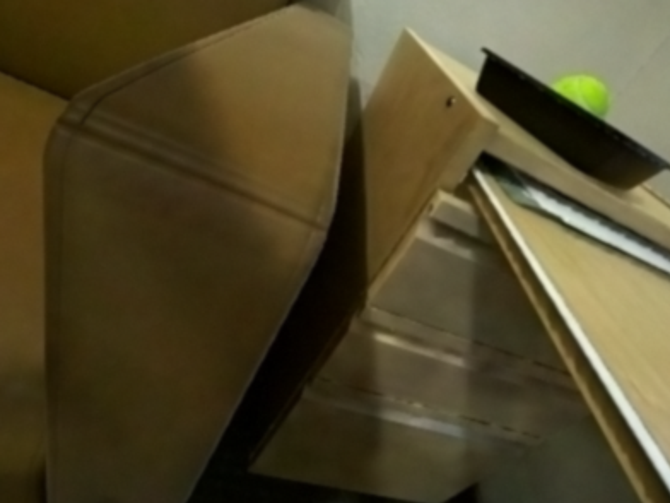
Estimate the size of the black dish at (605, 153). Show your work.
Actual span ≈ 20.4 cm
Edge pixels: (478, 75), (646, 180)
Apparent span = sqrt((646 - 478)^2 + (180 - 75)^2) = 198 px
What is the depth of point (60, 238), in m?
0.14
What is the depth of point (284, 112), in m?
0.20
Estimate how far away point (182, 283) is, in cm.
15.7
